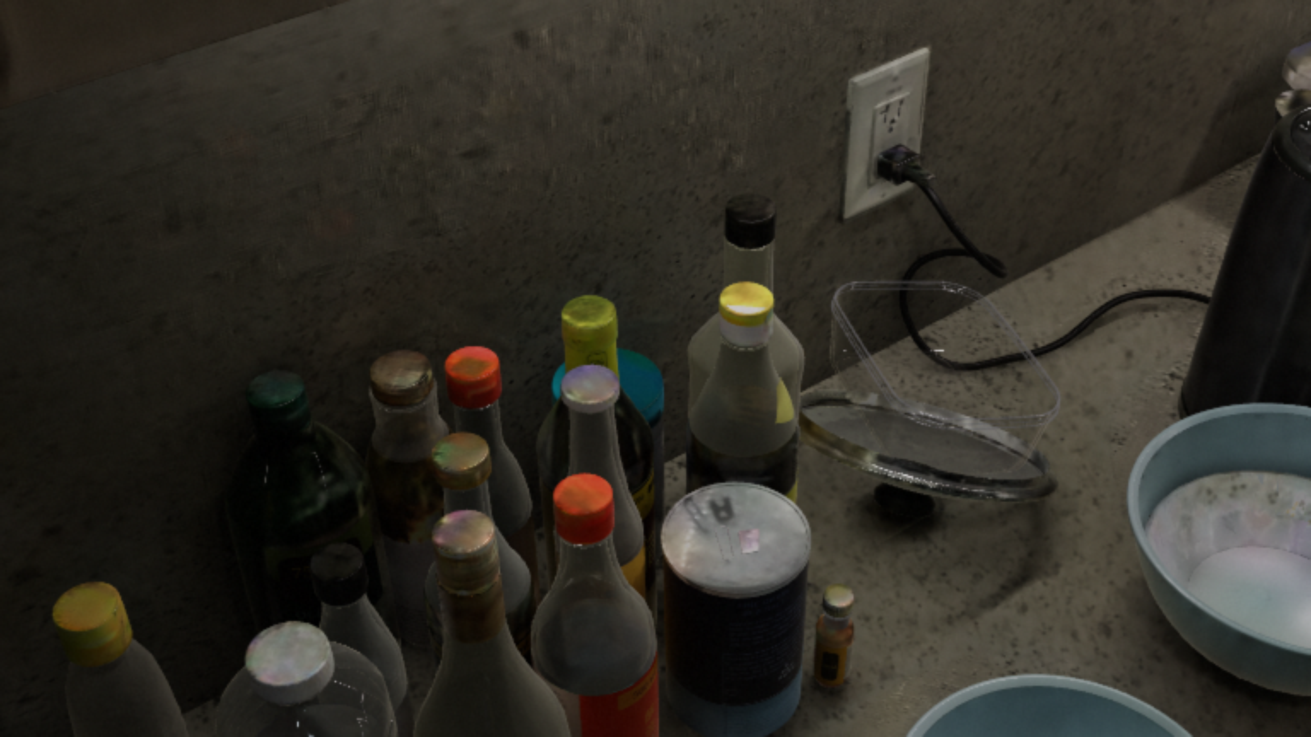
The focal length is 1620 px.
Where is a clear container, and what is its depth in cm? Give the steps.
Location: (944, 376)
Edge pixels: (838, 377), (1049, 377)
Size in the image = 1049 - 838 = 211 px
Real size ~ 14.8 cm
Depth = focal length * real size / size in the image = 1620 * 14.8 / 211 = 113.6 cm
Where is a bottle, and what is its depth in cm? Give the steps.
Location: (746, 442)
Edge pixels: (740, 482), (751, 283)
Size in the image = sqrt((751 - 740)**2 + (482 - 283)**2) = 199 px
Real size ~ 12.2 cm
Depth = focal length * real size / size in the image = 1620 * 12.2 / 199 = 99.3 cm
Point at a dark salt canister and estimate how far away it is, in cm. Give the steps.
Location: (741, 539)
Edge pixels: (664, 609), (805, 609)
Size in the image = 805 - 664 = 141 px
Real size ~ 8.2 cm
Depth = focal length * real size / size in the image = 1620 * 8.2 / 141 = 94.2 cm
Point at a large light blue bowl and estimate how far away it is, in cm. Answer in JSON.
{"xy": [1281, 446], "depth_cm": 107.4}
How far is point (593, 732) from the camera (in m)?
0.865
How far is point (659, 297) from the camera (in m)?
1.071
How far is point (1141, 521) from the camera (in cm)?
103.1
